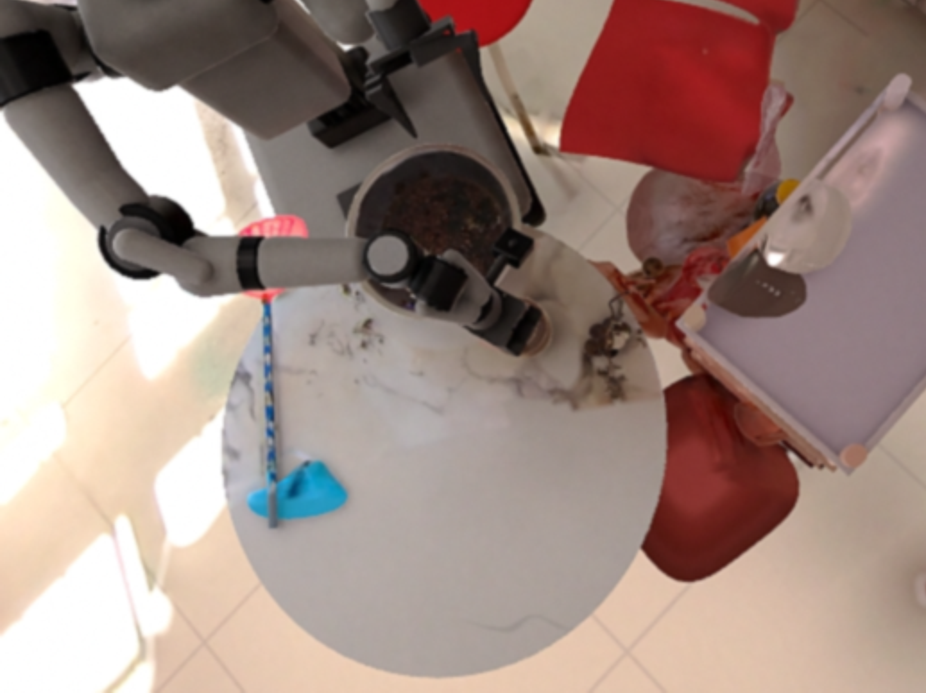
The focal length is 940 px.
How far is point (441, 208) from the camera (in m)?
1.48
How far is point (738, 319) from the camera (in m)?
1.18
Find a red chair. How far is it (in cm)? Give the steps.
Pixel: (663, 90)
Endpoints: (603, 24), (771, 64)
Size in pixels = √((771 - 603)² + (64 - 24)²) = 173 px
Physical size ≈ 31.6 cm
Depth = focal length · physical size / size in pixels = 940 · 31.6 / 173 = 171.7 cm
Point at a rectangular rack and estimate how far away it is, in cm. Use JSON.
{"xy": [923, 172], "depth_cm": 117.7}
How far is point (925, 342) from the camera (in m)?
1.14
